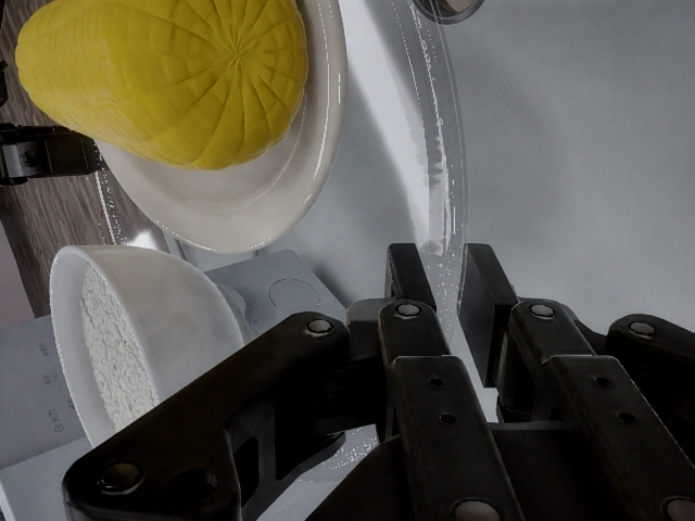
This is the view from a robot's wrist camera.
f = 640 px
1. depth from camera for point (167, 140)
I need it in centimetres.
14.8cm.
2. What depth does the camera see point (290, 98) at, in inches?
6.1in.
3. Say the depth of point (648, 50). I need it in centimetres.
27.9cm.
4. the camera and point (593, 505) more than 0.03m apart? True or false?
True.
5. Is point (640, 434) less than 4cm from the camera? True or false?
False.
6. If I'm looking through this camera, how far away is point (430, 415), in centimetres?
9.2cm.
